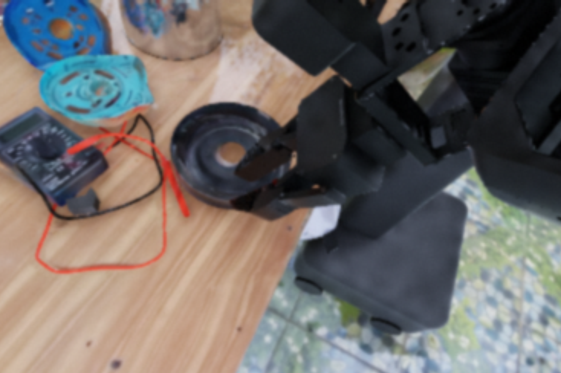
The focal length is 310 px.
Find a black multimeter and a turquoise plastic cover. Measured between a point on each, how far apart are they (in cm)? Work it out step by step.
Black multimeter: at (38, 132), depth ≈ 36.3 cm
Turquoise plastic cover: at (123, 80), depth ≈ 42.5 cm
Gap in the image plane ≈ 11.4 cm
Depth gap = 42.5 - 36.3 = 6.2 cm
Straight-line distance = √(gap in the image plane² + depth gap²) = √(11.4² + 6.2²) = 13.0 cm
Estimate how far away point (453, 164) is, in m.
0.58
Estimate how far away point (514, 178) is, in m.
0.14
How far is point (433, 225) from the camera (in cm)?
96.3
